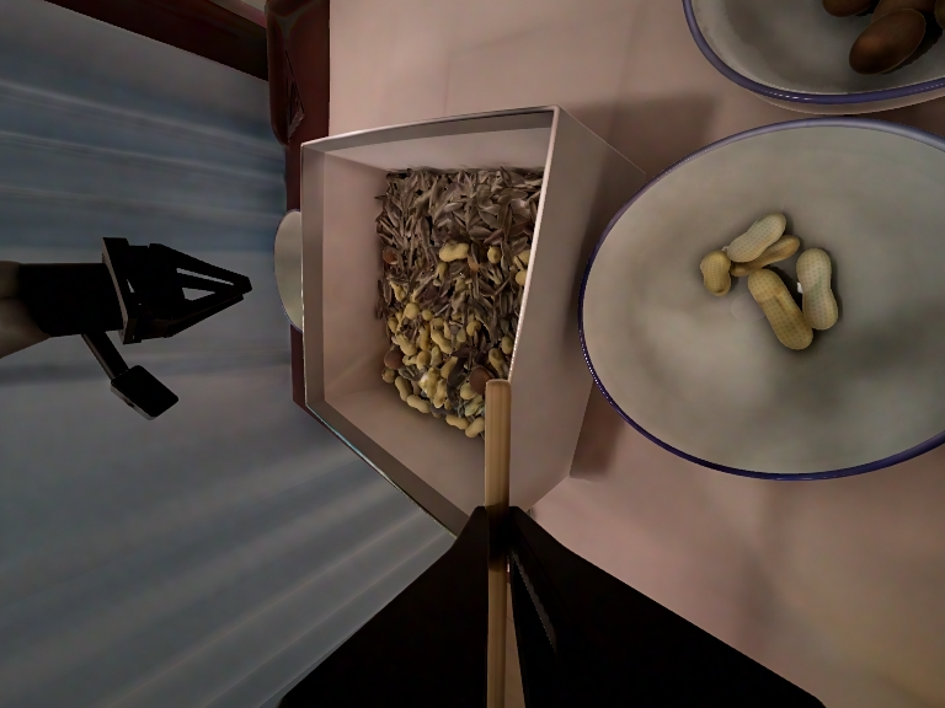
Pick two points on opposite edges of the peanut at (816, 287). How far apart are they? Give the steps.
Real size: about 3.8 cm
Edges: (810, 248), (823, 329)
Size in pixels = sqrt((823 - 810)^2 + (329 - 248)^2) = 82 px
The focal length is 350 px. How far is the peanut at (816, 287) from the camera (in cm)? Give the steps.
Distance = focal length * real size / size in pixels = 350 * 3.8 / 82 = 16.2 cm
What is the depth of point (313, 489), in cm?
80.2
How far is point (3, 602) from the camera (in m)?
0.484
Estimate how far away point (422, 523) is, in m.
1.151
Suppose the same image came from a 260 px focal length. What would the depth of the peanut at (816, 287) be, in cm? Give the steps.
Distance = focal length * real size / size in pixels = 260 * 3.8 / 82 = 12.0 cm
